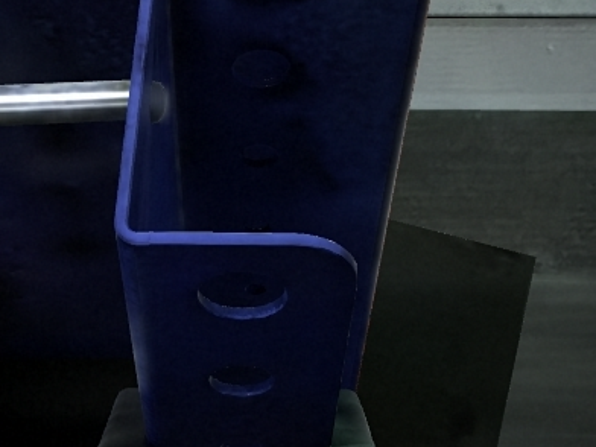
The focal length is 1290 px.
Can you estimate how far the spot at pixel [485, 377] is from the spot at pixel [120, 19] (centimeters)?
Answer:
16 centimetres
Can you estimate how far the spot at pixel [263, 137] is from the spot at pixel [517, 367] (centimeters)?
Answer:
124 centimetres
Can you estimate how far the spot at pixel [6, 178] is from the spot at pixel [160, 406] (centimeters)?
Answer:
11 centimetres
